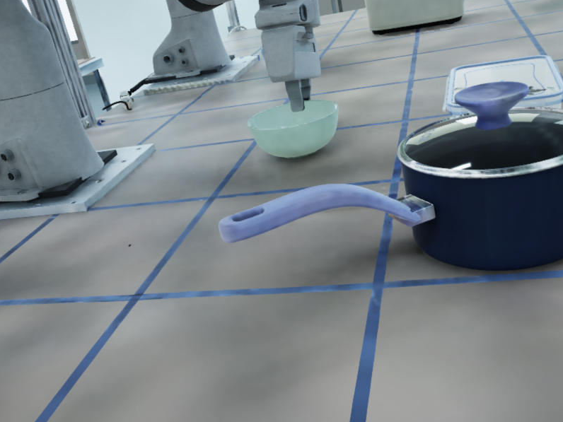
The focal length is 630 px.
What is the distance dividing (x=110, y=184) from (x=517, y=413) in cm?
70.5

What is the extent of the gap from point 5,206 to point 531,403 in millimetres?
792

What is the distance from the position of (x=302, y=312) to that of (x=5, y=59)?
0.591 m

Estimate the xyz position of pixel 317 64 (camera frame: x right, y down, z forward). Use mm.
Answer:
(58, -237, 1021)

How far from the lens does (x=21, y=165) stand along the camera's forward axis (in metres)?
0.913

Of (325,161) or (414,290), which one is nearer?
(414,290)

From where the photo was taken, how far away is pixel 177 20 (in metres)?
1.570

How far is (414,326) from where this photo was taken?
19.29 inches

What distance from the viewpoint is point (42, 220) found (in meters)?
0.885

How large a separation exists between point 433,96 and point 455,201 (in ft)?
1.918

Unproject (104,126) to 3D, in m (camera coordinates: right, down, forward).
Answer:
(-0.385, -0.184, 1.362)

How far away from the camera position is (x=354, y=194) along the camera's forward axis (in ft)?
1.673

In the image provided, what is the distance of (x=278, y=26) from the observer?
884mm

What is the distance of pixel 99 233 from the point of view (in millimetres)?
796

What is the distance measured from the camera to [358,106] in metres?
1.101

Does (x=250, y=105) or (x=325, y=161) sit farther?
(x=250, y=105)

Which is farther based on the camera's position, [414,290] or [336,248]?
[336,248]

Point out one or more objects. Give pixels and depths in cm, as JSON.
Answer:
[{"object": "dark blue saucepan", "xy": [480, 225], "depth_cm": 51.8}, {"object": "green bowl", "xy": [310, 122], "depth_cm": 85.4}]
